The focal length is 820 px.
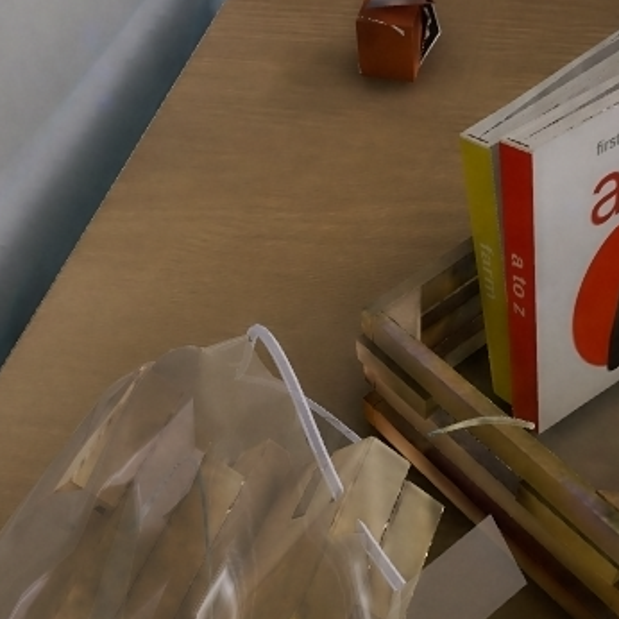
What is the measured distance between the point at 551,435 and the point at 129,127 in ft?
1.344

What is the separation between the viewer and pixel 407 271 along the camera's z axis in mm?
337

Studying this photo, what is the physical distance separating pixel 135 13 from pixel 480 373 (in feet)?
1.296

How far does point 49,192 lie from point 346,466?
0.378 m

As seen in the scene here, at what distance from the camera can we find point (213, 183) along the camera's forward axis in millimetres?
389

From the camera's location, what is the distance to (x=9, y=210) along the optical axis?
1.558 feet

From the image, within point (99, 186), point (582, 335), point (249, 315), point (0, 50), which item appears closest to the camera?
point (582, 335)

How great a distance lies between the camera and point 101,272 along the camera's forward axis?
359 millimetres

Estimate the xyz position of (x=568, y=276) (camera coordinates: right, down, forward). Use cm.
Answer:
(7.5, -0.9, 23.6)

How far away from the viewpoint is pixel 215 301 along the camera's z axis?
0.340 m

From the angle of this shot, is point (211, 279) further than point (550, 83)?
Yes

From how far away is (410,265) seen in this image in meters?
0.339

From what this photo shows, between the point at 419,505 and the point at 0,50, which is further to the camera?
the point at 0,50

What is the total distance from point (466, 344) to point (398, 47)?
18.0cm

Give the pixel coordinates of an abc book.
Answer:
(603, 233)

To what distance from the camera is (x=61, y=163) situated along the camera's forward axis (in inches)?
20.33

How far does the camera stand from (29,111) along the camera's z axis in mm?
481

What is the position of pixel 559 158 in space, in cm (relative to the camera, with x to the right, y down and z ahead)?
(6.4, -3.8, 21.3)
